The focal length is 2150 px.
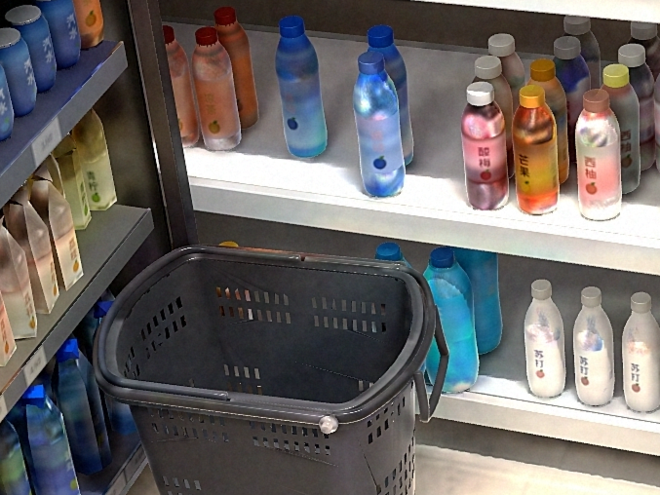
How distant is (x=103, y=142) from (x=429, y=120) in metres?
0.532

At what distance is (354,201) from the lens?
332.5 cm

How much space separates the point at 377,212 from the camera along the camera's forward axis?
130.11 inches

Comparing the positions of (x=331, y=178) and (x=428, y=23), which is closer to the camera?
(x=331, y=178)

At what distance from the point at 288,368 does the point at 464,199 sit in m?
0.429

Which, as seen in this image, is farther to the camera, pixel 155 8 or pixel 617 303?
pixel 617 303

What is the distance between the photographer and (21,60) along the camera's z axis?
304.6 centimetres

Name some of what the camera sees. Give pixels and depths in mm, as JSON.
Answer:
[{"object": "plum juice bottle", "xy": [481, 160], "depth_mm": 3205}, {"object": "white drink bottle", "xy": [650, 386], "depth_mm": 3349}, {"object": "empty black plastic basket", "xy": [241, 471], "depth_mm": 3244}]

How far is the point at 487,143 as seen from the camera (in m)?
3.188

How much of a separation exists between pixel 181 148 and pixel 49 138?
0.336 metres

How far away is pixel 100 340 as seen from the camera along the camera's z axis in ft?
10.649

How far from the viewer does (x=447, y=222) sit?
3.264 metres

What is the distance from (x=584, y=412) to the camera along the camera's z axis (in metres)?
3.401

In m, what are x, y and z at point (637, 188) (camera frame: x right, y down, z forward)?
(0.465, -0.089, 3.270)

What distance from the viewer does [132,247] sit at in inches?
133.24

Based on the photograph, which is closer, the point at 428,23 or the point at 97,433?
the point at 97,433

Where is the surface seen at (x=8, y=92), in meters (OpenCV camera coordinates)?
(-0.453, -0.219, 3.022)

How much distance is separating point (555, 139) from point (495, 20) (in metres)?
0.547
